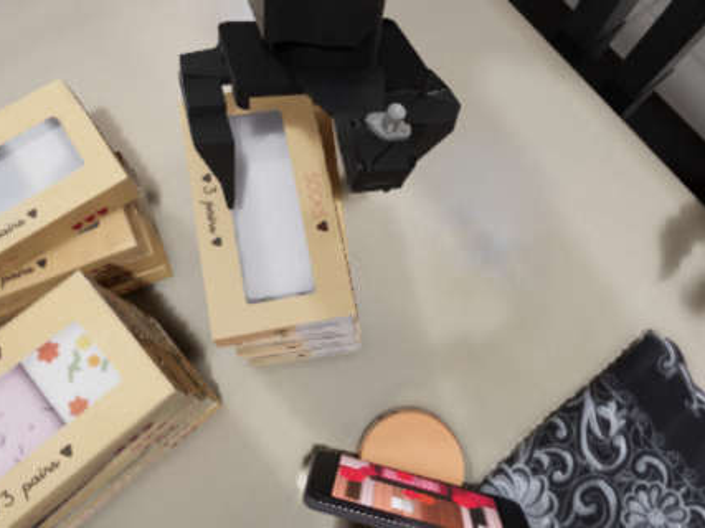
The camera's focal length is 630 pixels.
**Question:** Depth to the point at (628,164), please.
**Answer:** roughly 619 mm

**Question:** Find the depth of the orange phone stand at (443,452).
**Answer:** roughly 522 mm

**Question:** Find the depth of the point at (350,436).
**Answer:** roughly 533 mm

